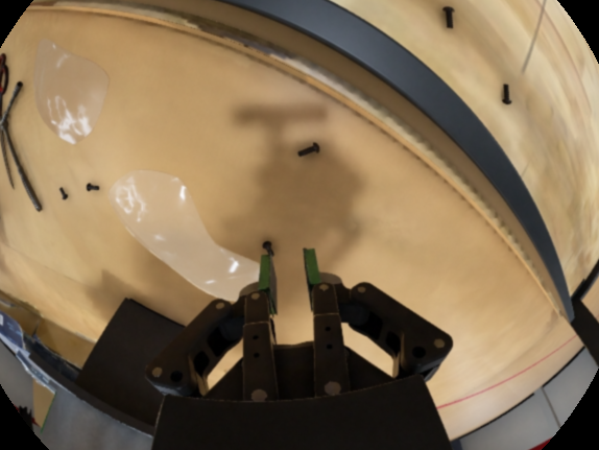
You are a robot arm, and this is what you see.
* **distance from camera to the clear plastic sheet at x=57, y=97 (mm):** 139
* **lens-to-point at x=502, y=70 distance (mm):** 124
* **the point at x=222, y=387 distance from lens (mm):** 72
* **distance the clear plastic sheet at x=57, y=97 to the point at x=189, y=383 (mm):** 332
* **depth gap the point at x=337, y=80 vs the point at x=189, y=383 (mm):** 71
